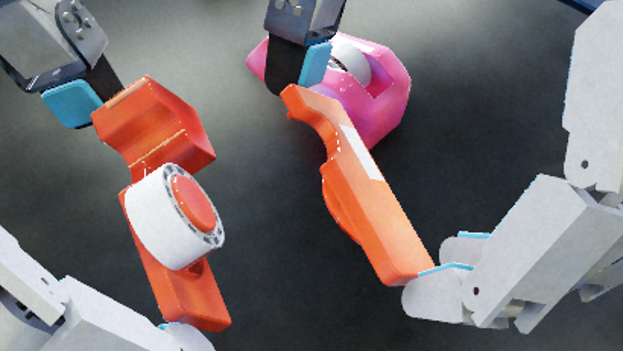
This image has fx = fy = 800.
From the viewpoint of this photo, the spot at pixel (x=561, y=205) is 24.8 cm away.
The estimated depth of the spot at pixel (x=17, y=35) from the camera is 29.4 cm.
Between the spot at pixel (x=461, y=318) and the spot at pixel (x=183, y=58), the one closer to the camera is the spot at pixel (x=461, y=318).
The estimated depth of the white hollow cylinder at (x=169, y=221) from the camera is 26.6 cm.
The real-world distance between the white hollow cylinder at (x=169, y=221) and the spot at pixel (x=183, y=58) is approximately 28.3 cm.
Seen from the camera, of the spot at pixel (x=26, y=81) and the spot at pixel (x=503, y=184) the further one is the spot at pixel (x=503, y=184).
